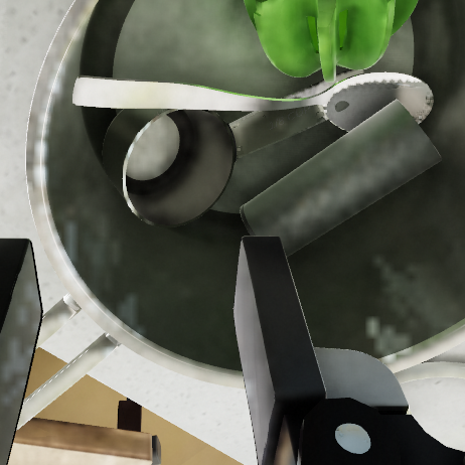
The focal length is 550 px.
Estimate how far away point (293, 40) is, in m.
0.198
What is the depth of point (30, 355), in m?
0.105
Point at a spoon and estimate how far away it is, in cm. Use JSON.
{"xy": [364, 102], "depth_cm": 24.3}
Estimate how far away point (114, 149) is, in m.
0.218
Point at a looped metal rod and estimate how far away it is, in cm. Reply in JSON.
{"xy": [426, 372], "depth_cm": 33.6}
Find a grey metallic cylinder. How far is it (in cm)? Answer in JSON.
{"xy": [317, 205], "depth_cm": 23.3}
